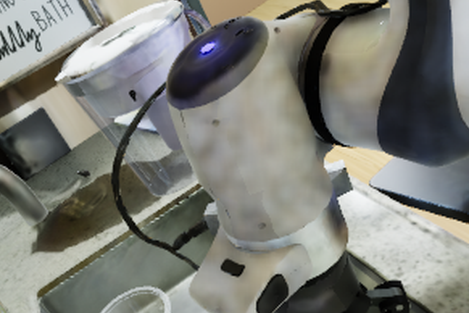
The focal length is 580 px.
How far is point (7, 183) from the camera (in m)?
0.56
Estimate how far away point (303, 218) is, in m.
0.39
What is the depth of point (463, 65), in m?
0.32
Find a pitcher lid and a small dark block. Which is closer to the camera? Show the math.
Pitcher lid: at (145, 21), depth ≈ 85.0 cm
Small dark block: at (41, 134), depth ≈ 128.3 cm
Comparison: 85.0 < 128.3
Closer: pitcher lid
